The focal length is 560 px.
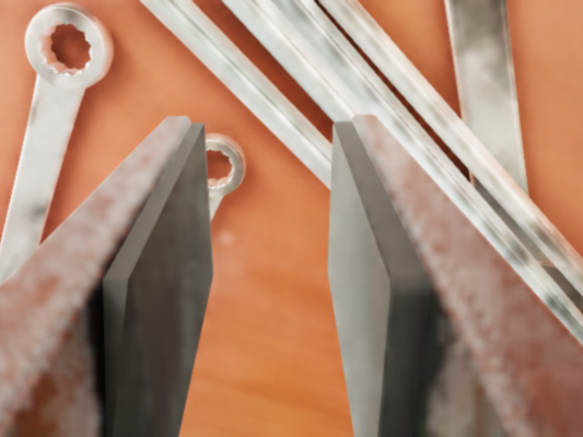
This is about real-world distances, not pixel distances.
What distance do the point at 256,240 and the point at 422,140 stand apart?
50mm

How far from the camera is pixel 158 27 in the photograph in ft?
0.40

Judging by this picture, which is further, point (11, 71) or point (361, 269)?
point (11, 71)

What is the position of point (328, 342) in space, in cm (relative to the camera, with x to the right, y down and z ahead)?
(1.0, 3.5, 15.8)

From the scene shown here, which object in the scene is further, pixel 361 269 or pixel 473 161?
pixel 473 161

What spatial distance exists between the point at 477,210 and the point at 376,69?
0.127 feet

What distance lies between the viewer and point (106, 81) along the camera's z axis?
127mm

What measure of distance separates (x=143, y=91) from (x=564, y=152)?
10.1 centimetres

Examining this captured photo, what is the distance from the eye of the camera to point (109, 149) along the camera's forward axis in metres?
0.13

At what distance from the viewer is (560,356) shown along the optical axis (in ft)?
0.11

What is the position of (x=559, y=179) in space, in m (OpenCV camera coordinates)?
(0.066, -0.010, 0.139)

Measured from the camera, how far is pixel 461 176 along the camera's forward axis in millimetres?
124

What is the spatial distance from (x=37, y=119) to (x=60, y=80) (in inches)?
0.47

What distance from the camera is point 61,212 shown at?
0.458 ft

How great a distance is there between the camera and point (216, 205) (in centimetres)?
13.5

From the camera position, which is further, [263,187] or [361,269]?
[263,187]

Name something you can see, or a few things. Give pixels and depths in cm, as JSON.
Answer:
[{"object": "small combination wrench", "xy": [225, 145], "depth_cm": 12.7}, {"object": "long offset ring wrench", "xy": [266, 109], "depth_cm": 11.2}]

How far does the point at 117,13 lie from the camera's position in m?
0.12
